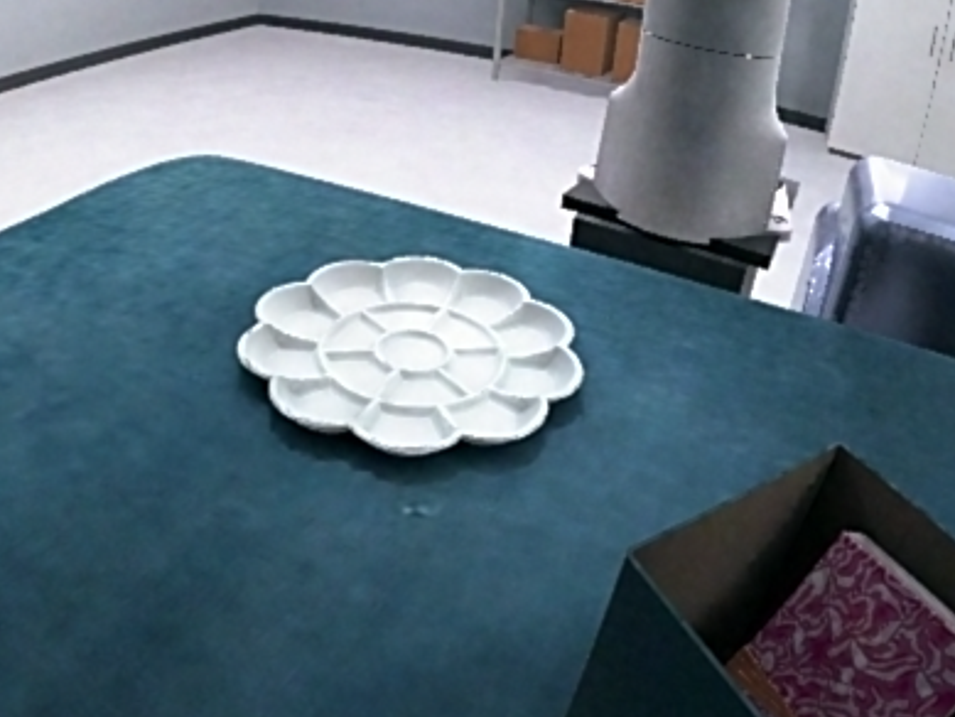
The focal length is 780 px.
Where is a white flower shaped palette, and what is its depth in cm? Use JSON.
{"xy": [479, 374], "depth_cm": 39.3}
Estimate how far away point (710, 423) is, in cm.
36.4
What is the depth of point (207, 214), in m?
0.552
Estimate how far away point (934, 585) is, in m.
0.169
